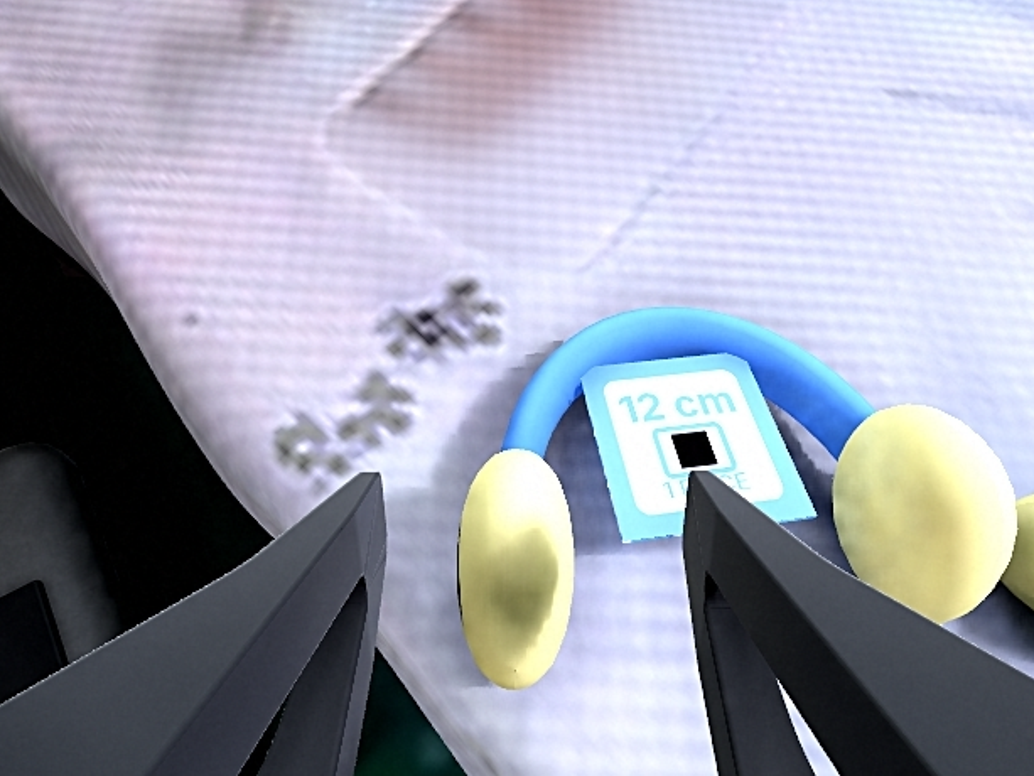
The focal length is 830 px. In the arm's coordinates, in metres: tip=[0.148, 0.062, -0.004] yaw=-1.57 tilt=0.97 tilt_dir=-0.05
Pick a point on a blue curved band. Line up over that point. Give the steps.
Blue curved band: pixel (667, 425)
Going straight down, the gripper lands at: (524, 544)
Error right in the image ≈ 0.034 m
Error up in the image ≈ 0.035 m
Image right, in the arm's axes = (cos(yaw), sin(yaw)) = (cos(-1.57), sin(-1.57)) = (0.001, -1.000)
Image up, in the arm's axes = (-sin(yaw), cos(yaw)) = (1.000, 0.001)
Move = error right * image right + error up * image up = 0.034 * (0.001, -1.000) + 0.035 * (1.000, 0.001) = (0.035, -0.034) m
New position = tip + move = (0.148, 0.062) + (0.035, -0.034) = (0.183, 0.028) m
Distance to move = sqrt(0.035^2 + (-0.034)^2) = 0.049 m
Lined up to begin with (within 0.02 m)? 0.049 >= 0.02, so no
